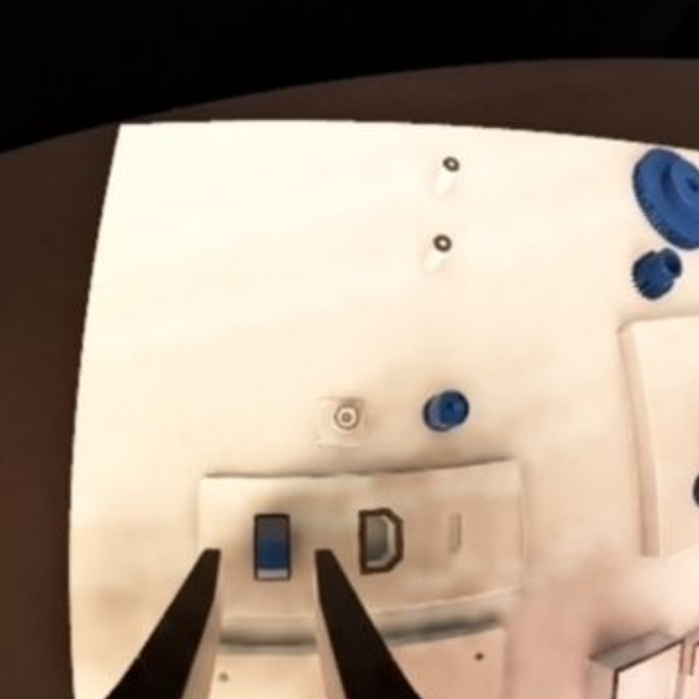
* **camera-nearest of the small blue block near (274, 552) and the small blue gear near (662, 276):** The small blue block.
* **depth to pixel (371, 635):** 90 millimeters.
* **depth order pixel (335, 103) vs pixel (310, 436) - farther:** Pixel (335, 103).
* **pixel (404, 538) distance from viewpoint:** 169 millimeters.
* **the small blue gear near (662, 276) ↔ the small blue block near (274, 552) distance:** 201 millimeters.
* **further back: pixel (227, 428) or pixel (158, 0):** Pixel (158, 0).
* **lens-to-pixel (532, 440) distance:** 193 millimeters.
